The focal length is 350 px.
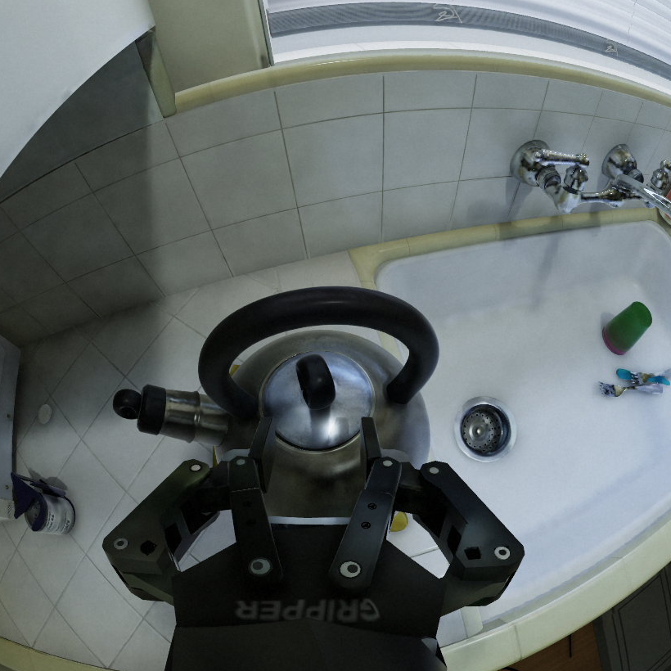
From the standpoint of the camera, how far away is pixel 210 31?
216mm

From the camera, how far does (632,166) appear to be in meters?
0.382

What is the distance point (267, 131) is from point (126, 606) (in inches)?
21.45

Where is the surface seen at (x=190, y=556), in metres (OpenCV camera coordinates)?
(-0.154, 0.236, 0.302)

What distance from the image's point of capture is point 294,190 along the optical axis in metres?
0.386

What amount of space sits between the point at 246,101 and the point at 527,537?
2.175 feet

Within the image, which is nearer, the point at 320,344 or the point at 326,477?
the point at 326,477

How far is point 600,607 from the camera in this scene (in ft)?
0.743

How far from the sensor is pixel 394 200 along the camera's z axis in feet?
1.418

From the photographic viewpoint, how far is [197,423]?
0.745 feet

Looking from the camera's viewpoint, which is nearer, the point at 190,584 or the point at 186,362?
the point at 190,584

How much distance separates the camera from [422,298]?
0.562 metres

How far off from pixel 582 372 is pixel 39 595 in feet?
3.120

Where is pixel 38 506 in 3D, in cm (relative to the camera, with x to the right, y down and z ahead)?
(-37.3, 21.4, 29.4)

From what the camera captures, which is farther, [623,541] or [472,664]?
[623,541]

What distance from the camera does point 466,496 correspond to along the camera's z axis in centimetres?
11.5

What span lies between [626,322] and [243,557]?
28.49 inches

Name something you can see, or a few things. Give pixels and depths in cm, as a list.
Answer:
- small container (34, 508): 28.8 cm
- kettle lid (319, 411): 22.3 cm
- silver kettle (236, 425): 23.3 cm
- green cup (618, 328): 53.4 cm
